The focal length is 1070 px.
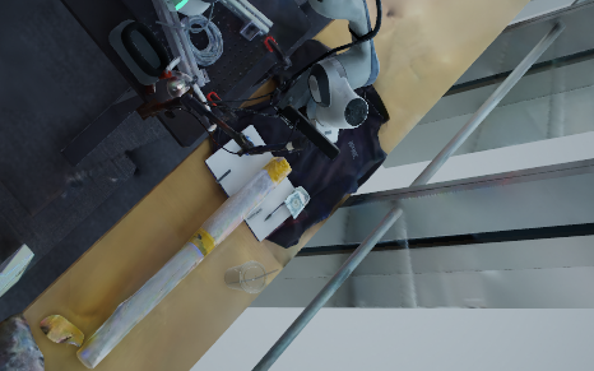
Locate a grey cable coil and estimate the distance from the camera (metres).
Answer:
(213, 33), 3.058 metres

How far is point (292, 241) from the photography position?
10.669 ft

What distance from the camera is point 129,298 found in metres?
2.959

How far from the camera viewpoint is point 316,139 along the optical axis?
102.60 inches

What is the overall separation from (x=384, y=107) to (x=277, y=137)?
0.438 m

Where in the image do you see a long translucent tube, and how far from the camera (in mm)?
(251, 199), 3154 mm

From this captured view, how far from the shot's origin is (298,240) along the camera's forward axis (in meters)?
3.280

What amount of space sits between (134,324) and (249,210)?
0.482 meters

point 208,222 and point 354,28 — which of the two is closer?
point 354,28

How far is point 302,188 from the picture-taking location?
3.308 meters

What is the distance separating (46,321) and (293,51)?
1166mm

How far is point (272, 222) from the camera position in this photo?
3250mm

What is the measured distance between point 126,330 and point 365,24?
3.511ft

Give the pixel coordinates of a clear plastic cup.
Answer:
[232, 278]

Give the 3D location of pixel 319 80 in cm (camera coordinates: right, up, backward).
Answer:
(5.4, 25.3, -258.5)

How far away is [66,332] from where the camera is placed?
287.8 cm

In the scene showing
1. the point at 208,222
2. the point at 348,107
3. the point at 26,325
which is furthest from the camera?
the point at 208,222

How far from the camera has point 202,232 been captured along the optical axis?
121.06 inches

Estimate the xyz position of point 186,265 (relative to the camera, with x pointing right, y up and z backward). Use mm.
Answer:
(-312, -227, -3029)

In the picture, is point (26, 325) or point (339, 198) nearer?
point (26, 325)
